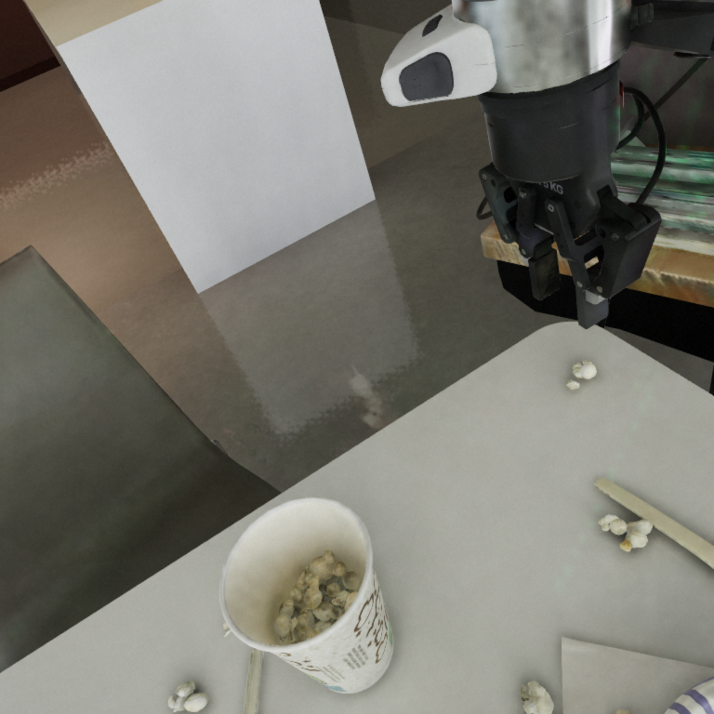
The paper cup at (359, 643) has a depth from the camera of 13.4 inches.
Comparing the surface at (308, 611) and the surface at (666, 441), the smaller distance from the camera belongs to the surface at (308, 611).
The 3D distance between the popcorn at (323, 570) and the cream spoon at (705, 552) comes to 9.4 inches.
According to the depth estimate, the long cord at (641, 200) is 22.8 inches from the camera.
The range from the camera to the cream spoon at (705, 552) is 15.0 inches.
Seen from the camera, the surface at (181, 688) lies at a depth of 16.1 inches.
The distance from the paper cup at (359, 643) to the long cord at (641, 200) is 18.6 inches.
